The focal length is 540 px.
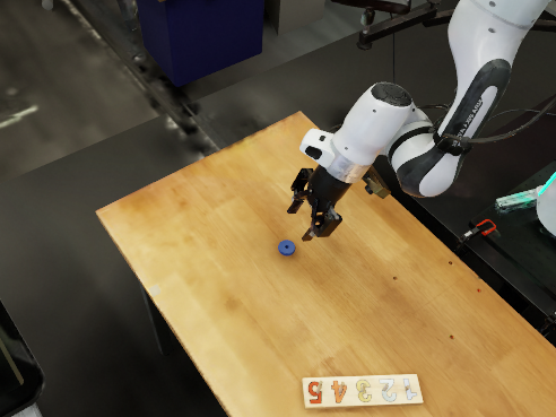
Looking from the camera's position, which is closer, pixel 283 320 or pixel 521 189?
pixel 283 320

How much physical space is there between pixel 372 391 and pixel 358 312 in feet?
0.540

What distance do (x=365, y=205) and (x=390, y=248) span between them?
0.125m

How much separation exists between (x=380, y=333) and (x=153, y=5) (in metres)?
1.944

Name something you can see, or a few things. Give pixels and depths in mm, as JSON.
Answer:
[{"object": "wooden peg board", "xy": [401, 396], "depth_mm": 993}]

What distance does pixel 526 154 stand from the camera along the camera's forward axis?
4.578ft

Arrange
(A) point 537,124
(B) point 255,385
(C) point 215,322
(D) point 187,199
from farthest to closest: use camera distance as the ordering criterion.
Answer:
(A) point 537,124 > (D) point 187,199 > (C) point 215,322 > (B) point 255,385

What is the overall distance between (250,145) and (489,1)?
2.290 ft

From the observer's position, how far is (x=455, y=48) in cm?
84.5

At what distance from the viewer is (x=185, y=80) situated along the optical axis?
2.638 meters

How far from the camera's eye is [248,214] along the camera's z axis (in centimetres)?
123.3

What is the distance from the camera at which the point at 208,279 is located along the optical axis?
112.4 centimetres

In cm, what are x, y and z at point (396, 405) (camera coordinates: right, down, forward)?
(21.3, 35.6, 98.6)

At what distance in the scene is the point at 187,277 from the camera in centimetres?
112.4

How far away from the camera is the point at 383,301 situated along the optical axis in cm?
112.1

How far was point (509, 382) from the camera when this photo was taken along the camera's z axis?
1035mm

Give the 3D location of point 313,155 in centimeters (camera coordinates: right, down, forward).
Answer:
(6.4, -9.7, 98.8)

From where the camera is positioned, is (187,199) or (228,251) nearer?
(228,251)
